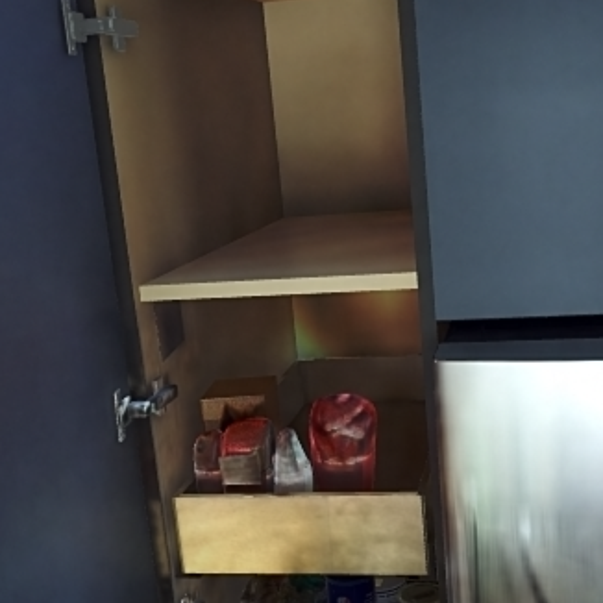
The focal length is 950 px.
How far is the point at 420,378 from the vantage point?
5.905 ft

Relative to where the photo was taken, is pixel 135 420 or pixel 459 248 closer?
pixel 459 248

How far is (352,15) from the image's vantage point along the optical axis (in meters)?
1.734

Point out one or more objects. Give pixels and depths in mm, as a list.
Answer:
- red bag (352, 441): 1231 mm

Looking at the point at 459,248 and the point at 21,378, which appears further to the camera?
the point at 459,248

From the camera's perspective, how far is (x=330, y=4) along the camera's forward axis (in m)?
1.739

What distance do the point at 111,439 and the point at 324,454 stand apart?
0.915ft

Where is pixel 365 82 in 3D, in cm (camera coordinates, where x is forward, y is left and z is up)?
(175.3, -11.8, 40.2)

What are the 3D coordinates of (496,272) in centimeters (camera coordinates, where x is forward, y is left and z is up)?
(103.4, -21.3, 3.1)

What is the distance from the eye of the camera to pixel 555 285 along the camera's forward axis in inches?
40.23

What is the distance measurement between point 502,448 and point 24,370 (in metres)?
0.489

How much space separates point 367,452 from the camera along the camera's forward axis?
124.3cm

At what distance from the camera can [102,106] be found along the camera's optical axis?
112.7cm

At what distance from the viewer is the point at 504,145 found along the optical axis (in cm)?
100.5

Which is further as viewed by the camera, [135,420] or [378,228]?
[378,228]

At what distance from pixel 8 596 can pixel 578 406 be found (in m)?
0.582

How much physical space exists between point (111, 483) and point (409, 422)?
0.693 meters

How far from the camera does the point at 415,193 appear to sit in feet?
3.479
